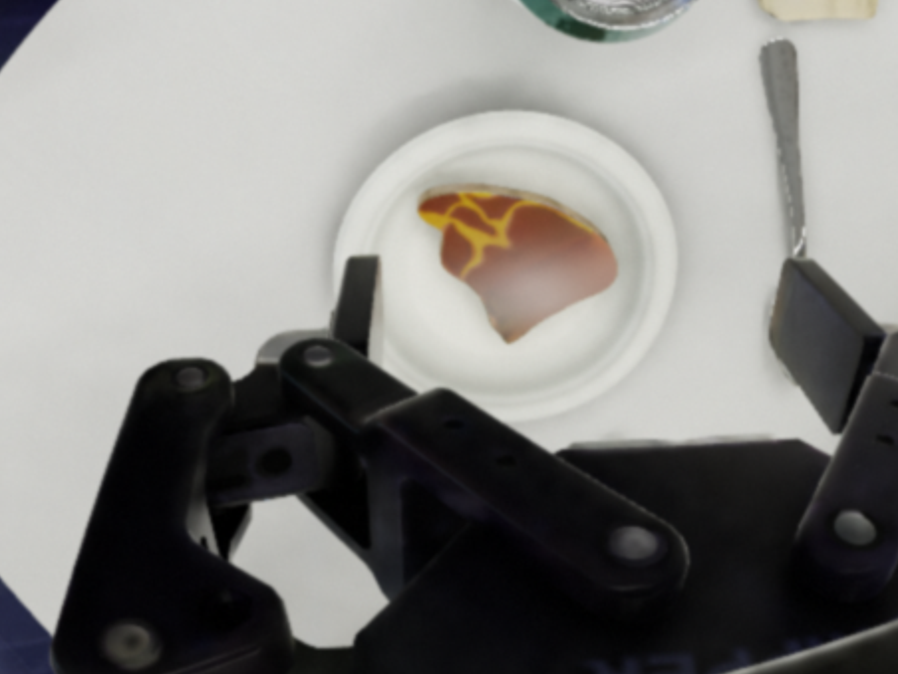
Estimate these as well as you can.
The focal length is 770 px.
(1) Can you estimate how wide the toy steak actually is? Tell me briefly.
Solution: Close to 2.3 in.
(2) camera to the toy steak distance pls
Tell me briefly.
Solution: Depth: 13.1 in.
